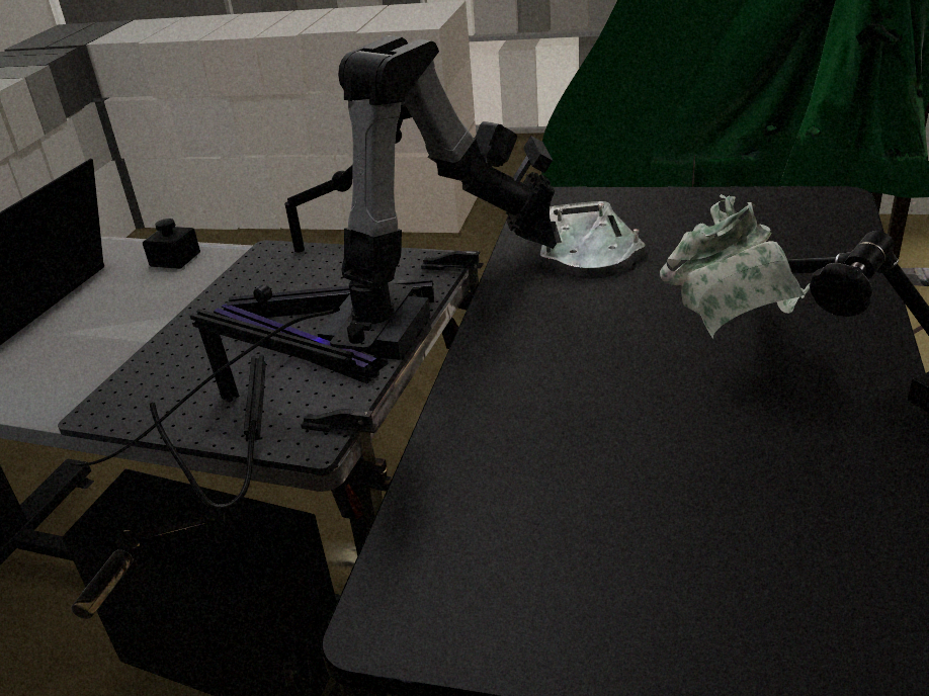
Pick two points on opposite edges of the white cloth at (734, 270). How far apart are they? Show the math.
Actual size ≈ 13.2 cm
Endpoints: (690, 309), (769, 241)
Apparent size = √((769 − 690)² + (309 − 241)²) = 104 px
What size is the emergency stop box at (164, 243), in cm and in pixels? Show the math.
Actual size ≈ 10.9 cm
Endpoints: (142, 243), (198, 243)
Apparent size = 198 − 142 = 56 px
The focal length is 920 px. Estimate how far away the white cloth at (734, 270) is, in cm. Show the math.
Distance = focal length × actual size / apparent size = 920 × 13.2 / 104 = 116.8 cm
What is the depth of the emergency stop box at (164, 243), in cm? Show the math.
Distance = focal length × actual size / apparent size = 920 × 10.9 / 56 = 179.1 cm
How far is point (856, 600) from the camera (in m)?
0.981
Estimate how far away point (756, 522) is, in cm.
109.2
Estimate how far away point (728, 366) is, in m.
1.359
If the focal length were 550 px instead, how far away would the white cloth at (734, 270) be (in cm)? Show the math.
Distance = focal length × actual size / apparent size = 550 × 13.2 / 104 = 69.8 cm
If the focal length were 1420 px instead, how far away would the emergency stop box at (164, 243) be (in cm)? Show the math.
Distance = focal length × actual size / apparent size = 1420 × 10.9 / 56 = 276.4 cm
